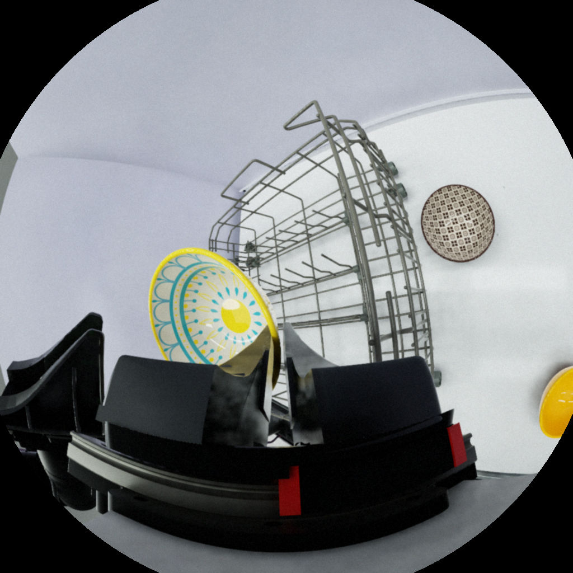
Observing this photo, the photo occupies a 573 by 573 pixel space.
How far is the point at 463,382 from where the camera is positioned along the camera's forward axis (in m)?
0.250

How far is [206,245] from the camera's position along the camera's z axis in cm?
70.8

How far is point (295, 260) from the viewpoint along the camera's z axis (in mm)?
552

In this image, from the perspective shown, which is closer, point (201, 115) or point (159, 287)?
point (159, 287)

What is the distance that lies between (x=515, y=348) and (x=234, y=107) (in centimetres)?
69.8

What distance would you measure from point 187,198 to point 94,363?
0.686m

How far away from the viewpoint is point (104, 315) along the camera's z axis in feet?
1.566

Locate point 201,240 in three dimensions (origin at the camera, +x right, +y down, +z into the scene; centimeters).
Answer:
(-29.4, -15.7, 69.3)

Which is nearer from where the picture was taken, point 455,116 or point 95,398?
point 95,398

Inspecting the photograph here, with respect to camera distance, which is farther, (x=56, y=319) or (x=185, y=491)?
(x=56, y=319)

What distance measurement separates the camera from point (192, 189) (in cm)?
66.0

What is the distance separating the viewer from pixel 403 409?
0.024 m

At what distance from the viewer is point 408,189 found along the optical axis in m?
0.334

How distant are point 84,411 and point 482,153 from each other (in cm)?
60.4

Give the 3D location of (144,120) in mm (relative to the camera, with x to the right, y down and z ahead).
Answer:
(-342, -399, 329)

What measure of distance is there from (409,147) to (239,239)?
62.1 centimetres

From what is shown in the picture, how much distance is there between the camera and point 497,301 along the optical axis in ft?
0.723
